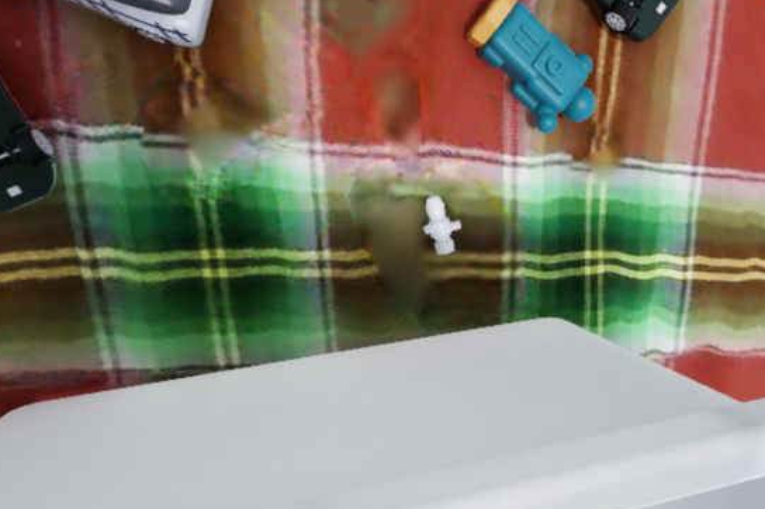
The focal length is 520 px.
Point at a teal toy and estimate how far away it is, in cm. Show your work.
Pixel: (543, 62)
Opposite edges: (490, 1), (584, 119)
Span in the image = √((584 - 490)² + (119 - 1)²) = 151 px
True span ≈ 5.4 cm
Depth = focal length × true span / span in the image = 520 × 5.4 / 151 = 18.6 cm
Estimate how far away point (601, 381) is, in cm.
14.8
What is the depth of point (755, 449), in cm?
9.5
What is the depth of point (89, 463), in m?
0.13
